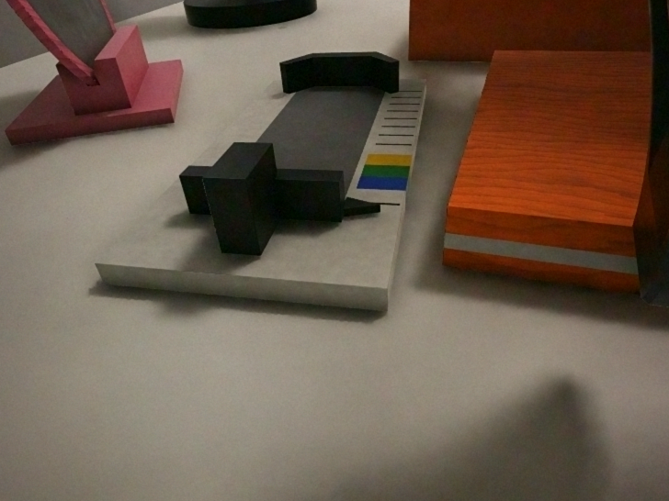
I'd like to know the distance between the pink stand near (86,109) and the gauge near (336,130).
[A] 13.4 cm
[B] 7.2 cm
A
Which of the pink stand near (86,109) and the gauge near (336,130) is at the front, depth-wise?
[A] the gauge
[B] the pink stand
A
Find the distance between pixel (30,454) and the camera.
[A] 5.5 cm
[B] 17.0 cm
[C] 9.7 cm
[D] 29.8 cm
C
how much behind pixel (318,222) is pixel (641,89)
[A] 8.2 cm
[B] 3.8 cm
B
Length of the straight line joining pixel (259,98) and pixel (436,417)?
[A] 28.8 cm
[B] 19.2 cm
B
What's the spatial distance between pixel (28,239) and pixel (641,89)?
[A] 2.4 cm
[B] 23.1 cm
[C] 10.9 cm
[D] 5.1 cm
B
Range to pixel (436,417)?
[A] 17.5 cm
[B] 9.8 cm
B
